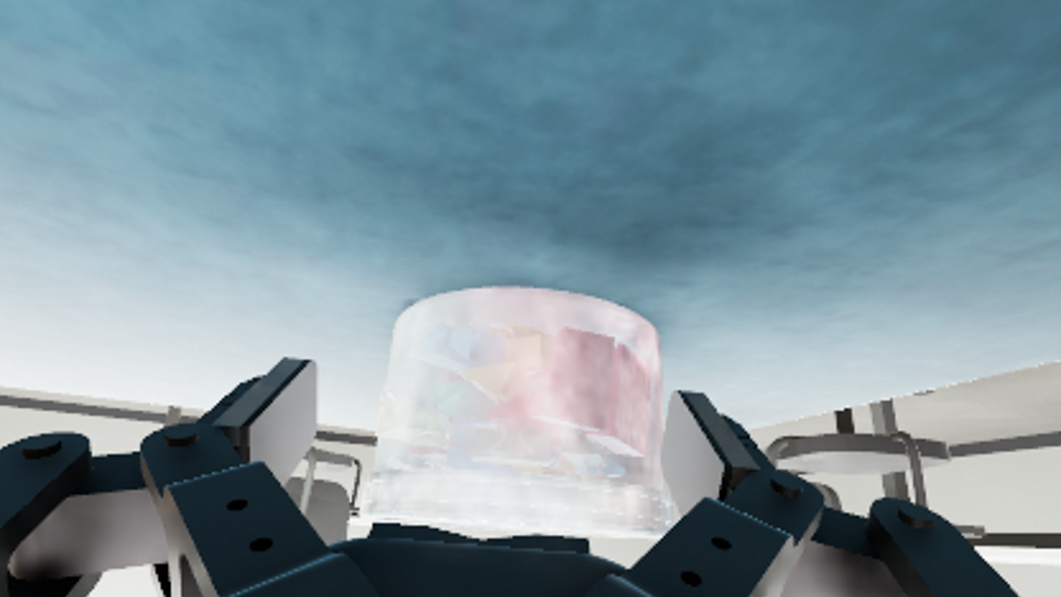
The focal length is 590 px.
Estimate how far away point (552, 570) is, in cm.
7.7
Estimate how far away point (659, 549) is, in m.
0.074
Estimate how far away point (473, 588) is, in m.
0.073
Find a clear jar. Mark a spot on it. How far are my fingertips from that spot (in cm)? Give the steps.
Where the fingertips would meet: at (493, 402), depth: about 15.1 cm
Clear jar: at (557, 417), depth: about 16.2 cm
Ahead = object depth - fingertip depth = 16.2 - 15.1 = 1.1 cm
Right of the fingertips: about 1.7 cm
Down from the fingertips: about 0.6 cm
Distance = sqrt(ahead^2 + right^2 + down^2) = sqrt(1.1^2 + 1.7^2 + 0.6^2) = 2.1 cm
